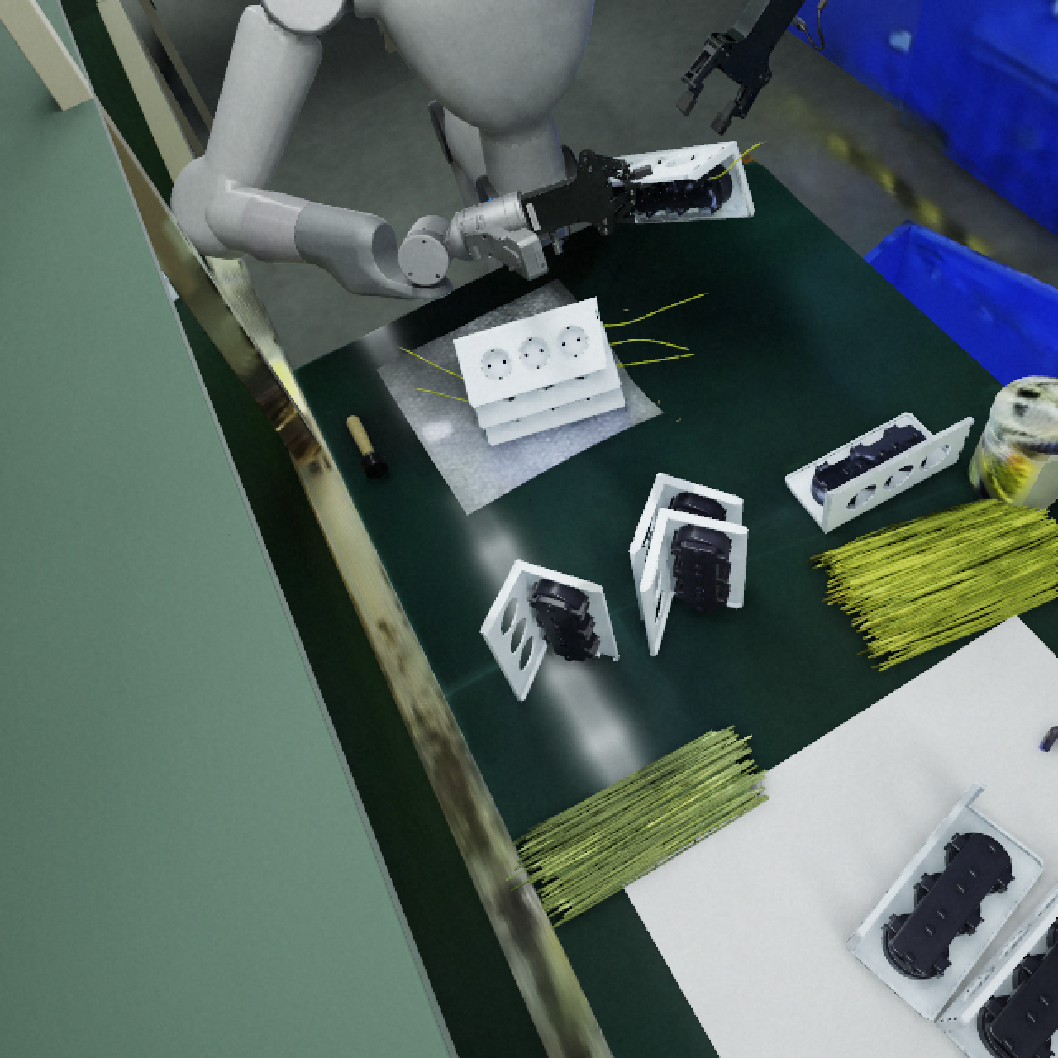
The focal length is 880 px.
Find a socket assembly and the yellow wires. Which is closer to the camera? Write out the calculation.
Socket assembly: at (928, 903), depth: about 77.2 cm
Yellow wires: at (590, 862), depth: about 85.1 cm
Compare the depths: 77.2 < 85.1
Answer: socket assembly
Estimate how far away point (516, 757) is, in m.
0.938
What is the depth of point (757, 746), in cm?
89.8
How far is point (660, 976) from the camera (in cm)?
80.8
